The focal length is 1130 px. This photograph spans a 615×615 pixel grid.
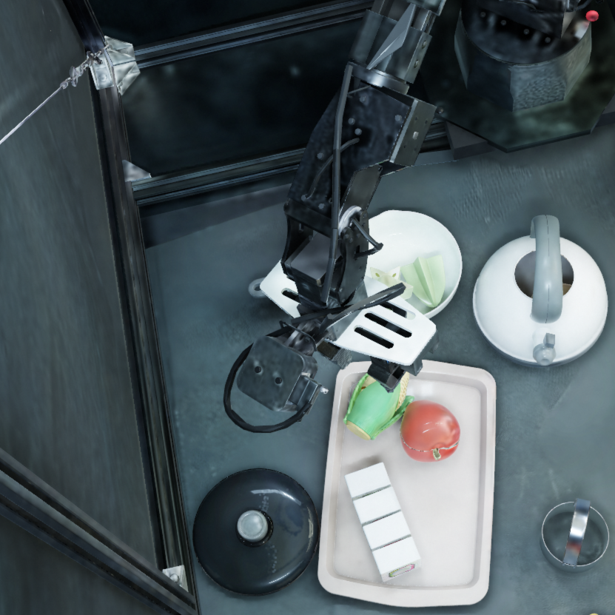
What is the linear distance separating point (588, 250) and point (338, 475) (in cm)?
32.9

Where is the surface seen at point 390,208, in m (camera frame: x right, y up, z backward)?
(0.084, 0.100, -1.141)

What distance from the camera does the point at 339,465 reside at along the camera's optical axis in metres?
1.03

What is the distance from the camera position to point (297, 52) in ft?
4.04

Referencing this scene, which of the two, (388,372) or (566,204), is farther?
(566,204)

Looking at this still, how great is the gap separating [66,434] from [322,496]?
1.021 feet

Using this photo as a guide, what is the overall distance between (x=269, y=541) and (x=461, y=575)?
17.1cm

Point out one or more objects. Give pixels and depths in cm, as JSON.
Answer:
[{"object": "red toy food", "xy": [419, 425], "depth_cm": 98.7}, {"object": "black pot lid", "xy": [261, 509], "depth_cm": 101.5}, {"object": "white toy kettle", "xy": [540, 264], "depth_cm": 96.2}]

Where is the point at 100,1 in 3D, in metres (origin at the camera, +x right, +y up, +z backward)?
(-0.214, 0.317, -1.172)

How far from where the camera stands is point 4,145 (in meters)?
0.81

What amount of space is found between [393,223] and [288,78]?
0.22 meters

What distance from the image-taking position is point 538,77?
3.523 ft

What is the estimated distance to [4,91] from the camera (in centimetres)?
84.2

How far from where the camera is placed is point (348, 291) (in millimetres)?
835

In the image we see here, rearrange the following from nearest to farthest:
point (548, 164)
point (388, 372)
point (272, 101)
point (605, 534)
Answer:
point (388, 372), point (605, 534), point (548, 164), point (272, 101)

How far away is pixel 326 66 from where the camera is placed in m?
1.22

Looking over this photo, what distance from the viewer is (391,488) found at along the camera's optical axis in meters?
0.98

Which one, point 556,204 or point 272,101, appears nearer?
point 556,204
